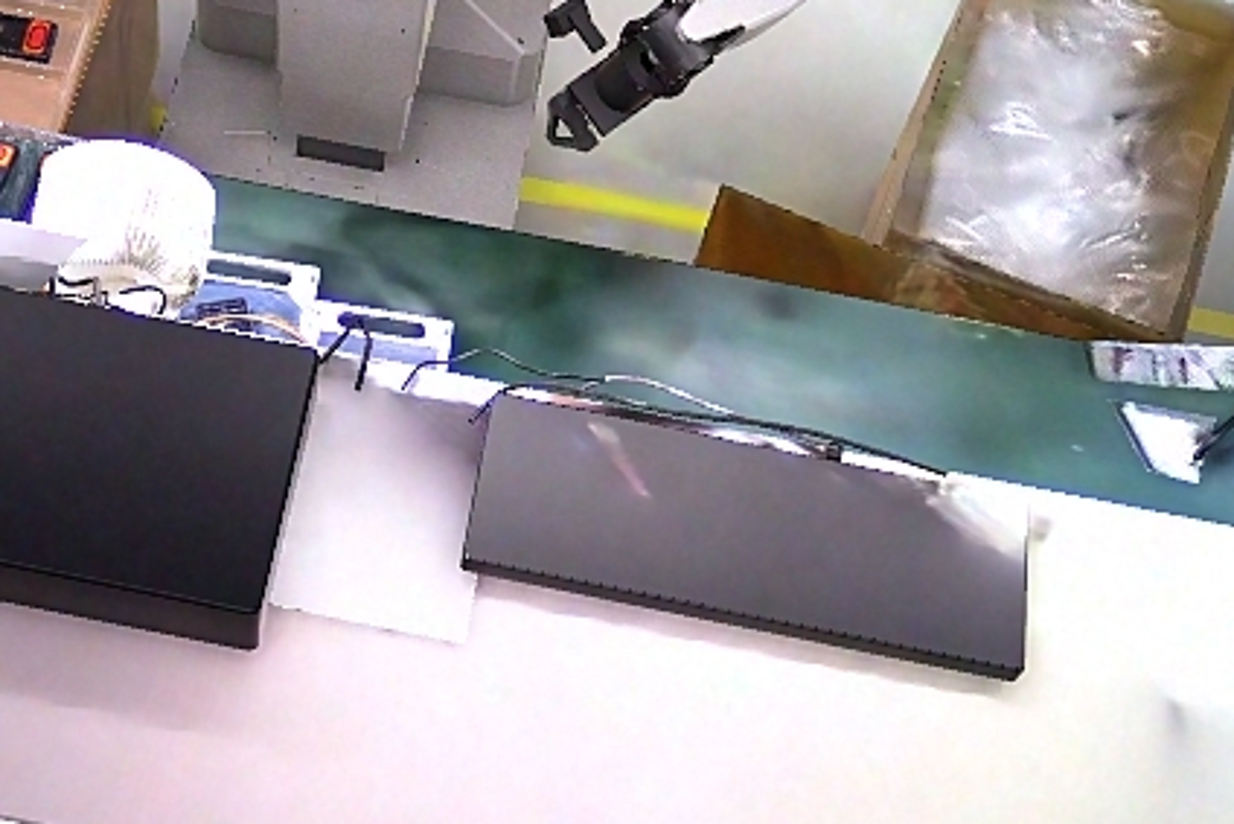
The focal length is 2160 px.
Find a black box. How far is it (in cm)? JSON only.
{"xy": [100, 441], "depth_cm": 156.4}
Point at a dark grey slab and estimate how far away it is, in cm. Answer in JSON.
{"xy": [752, 510], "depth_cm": 162.6}
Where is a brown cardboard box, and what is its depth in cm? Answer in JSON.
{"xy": [132, 10], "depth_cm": 261.6}
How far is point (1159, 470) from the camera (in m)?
2.175
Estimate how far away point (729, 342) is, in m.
2.223
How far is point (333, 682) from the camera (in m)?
1.549
